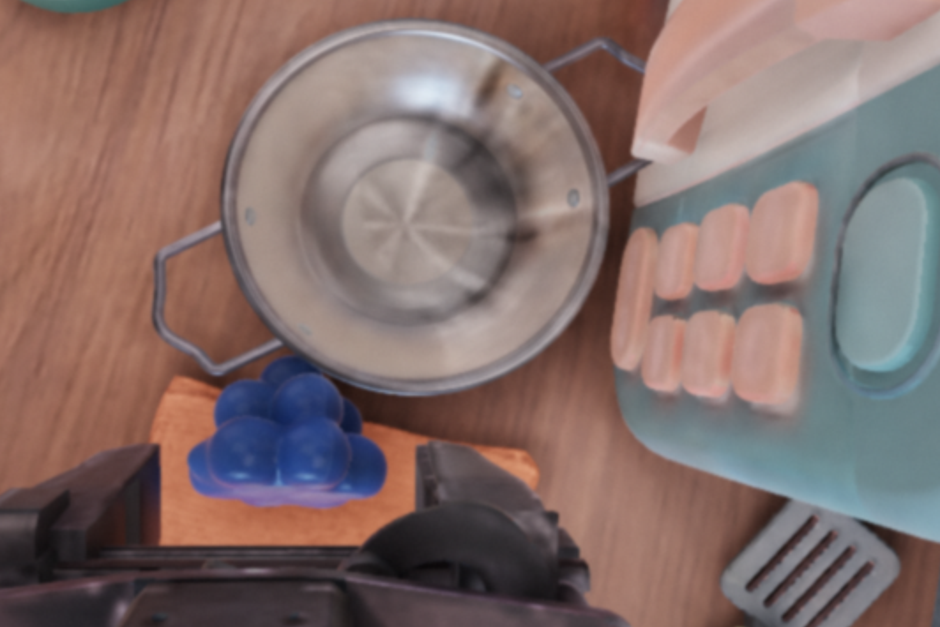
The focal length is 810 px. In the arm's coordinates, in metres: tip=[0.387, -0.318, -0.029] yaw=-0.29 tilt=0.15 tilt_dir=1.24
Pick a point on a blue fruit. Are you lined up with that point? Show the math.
Blue fruit: pixel (278, 415)
Going straight down, the gripper lands at: (293, 486)
Error right in the image ~ -0.004 m
Error up in the image ~ 0.016 m
Image right, in the arm's axes = (cos(yaw), sin(yaw)) = (cos(-0.29), sin(-0.29)) = (0.958, -0.286)
Image up, in the arm's axes = (-sin(yaw), cos(yaw)) = (0.286, 0.958)
Move = error right * image right + error up * image up = -0.004 * (0.958, -0.286) + 0.016 * (0.286, 0.958) = (0.001, 0.016) m
Goal = tip + move = (0.387, -0.318) + (0.001, 0.016) = (0.388, -0.302) m
Length of the move = sqrt(0.001**2 + 0.016**2) = 0.016 m
Lined up (within 0.02 m)? 0.016 < 0.02, so yes
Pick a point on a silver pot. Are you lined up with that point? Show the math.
Silver pot: pixel (432, 232)
Going straight down, the gripper lands at: (293, 486)
Error right in the image ~ 0.036 m
Error up in the image ~ 0.066 m
Image right, in the arm's axes = (cos(yaw), sin(yaw)) = (cos(-0.29), sin(-0.29)) = (0.958, -0.286)
Image up, in the arm's axes = (-sin(yaw), cos(yaw)) = (0.286, 0.958)
Move = error right * image right + error up * image up = 0.036 * (0.958, -0.286) + 0.066 * (0.286, 0.958) = (0.053, 0.053) m
Goal = tip + move = (0.387, -0.318) + (0.053, 0.053) = (0.440, -0.265) m
Length of the move = sqrt(0.053**2 + 0.053**2) = 0.075 m
Lined up (within 0.02 m)? 0.075 >= 0.02, so no
